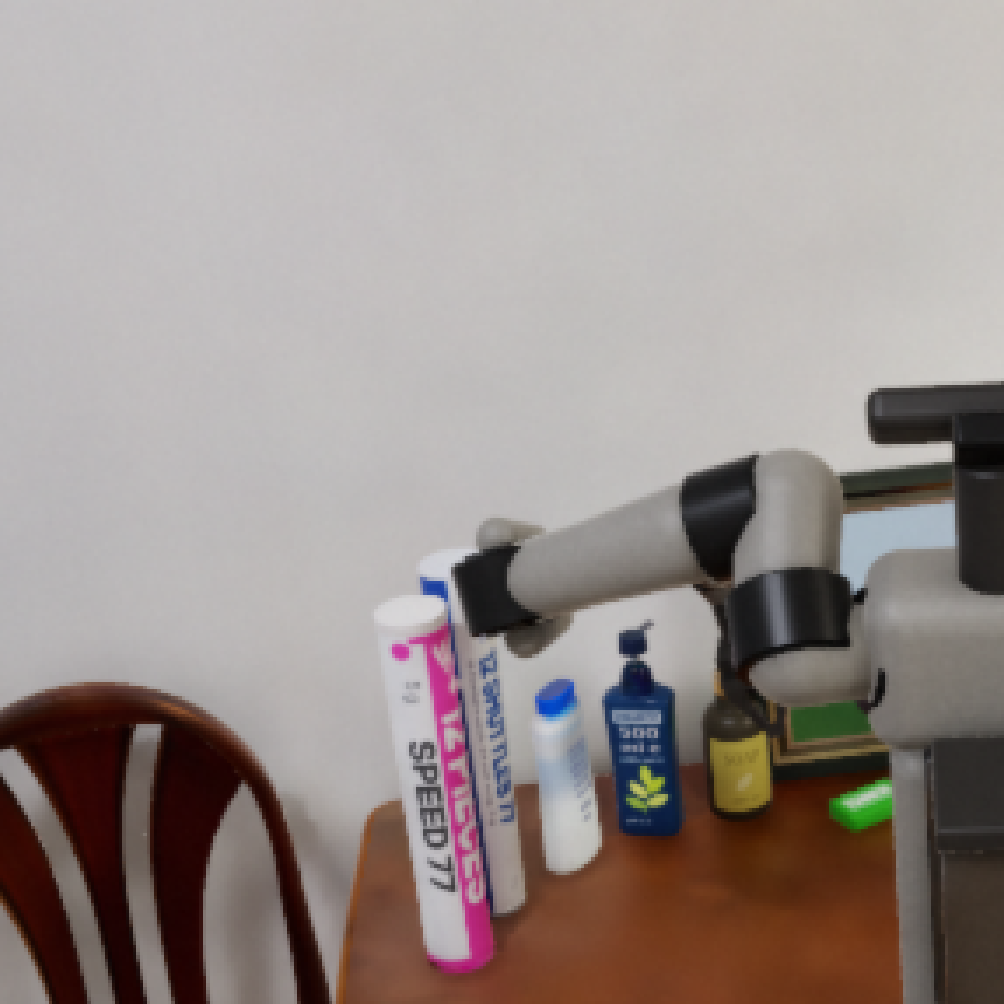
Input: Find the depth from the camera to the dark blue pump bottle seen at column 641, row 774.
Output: 223 cm
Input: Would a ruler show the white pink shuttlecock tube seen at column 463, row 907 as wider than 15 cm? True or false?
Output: False
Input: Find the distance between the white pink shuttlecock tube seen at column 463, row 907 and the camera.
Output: 204 cm
